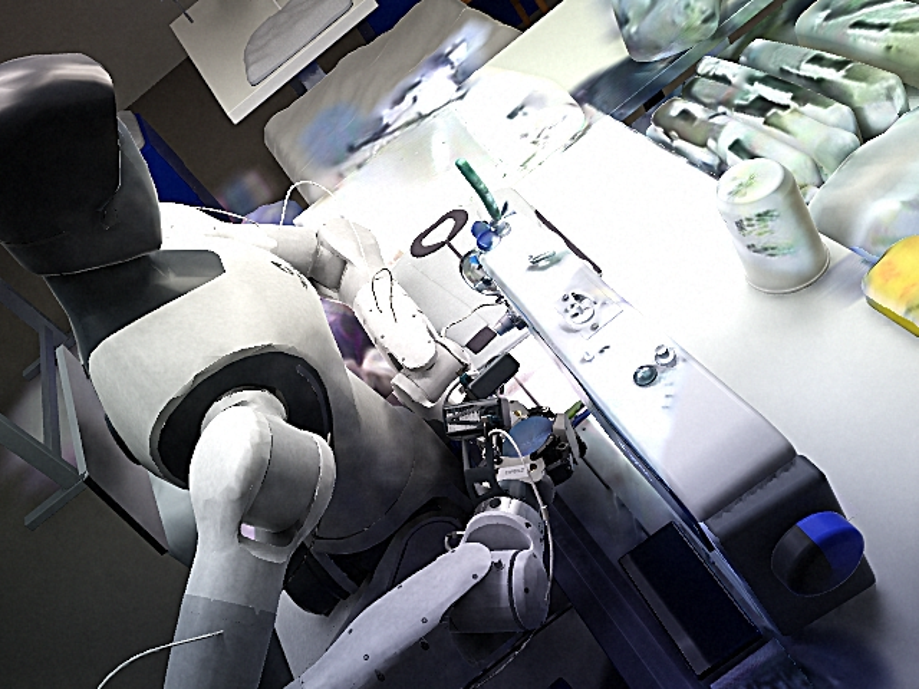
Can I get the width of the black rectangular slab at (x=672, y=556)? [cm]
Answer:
approx. 7.8 centimetres
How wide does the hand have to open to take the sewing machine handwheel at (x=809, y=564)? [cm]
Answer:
approx. 7.3 centimetres
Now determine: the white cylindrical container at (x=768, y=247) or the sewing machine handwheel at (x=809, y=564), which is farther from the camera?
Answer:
the white cylindrical container
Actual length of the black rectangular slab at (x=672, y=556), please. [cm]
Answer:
approx. 16.0 centimetres
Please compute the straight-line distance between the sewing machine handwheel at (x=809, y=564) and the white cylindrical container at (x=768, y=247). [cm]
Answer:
approx. 47.2 centimetres
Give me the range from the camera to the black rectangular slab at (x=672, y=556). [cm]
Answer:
approx. 98.0 centimetres
